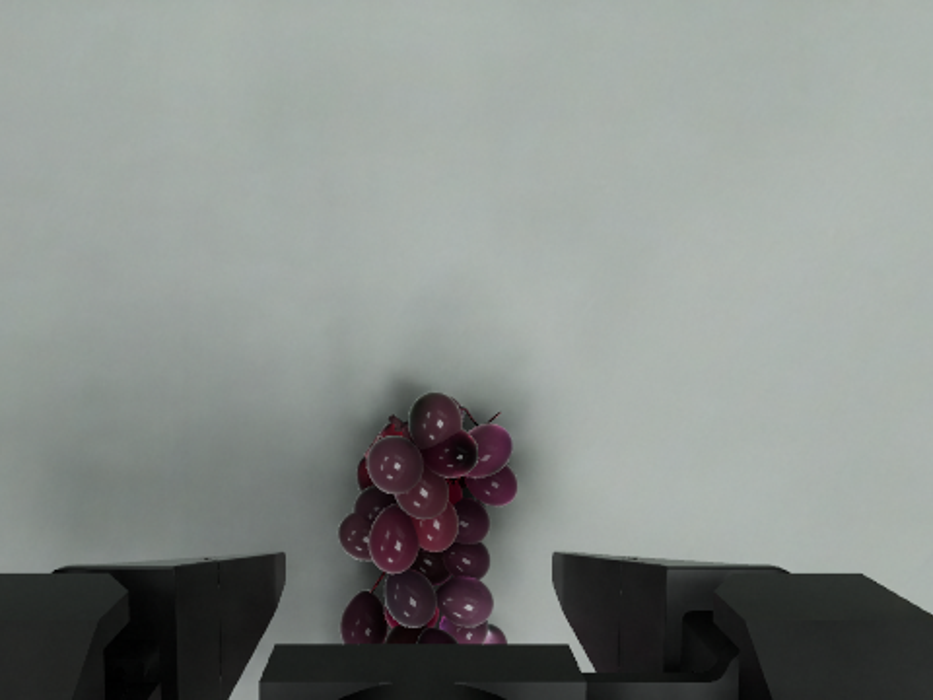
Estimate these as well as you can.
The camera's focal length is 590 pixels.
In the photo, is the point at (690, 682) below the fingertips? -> Yes.
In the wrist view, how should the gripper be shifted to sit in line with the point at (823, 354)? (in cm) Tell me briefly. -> Approximately 16.9 cm to the right and 6.4 cm up.
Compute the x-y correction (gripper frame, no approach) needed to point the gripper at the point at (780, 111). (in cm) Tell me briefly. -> Roughly 13.6 cm to the right and 15.7 cm up.
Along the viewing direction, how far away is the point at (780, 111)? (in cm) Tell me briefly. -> Looks like 22.3 cm.
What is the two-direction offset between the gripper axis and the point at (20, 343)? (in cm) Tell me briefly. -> Roughly 13.8 cm to the left and 7.1 cm up.
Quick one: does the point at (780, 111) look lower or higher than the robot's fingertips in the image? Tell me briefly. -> The point at (780, 111) is higher in the image.
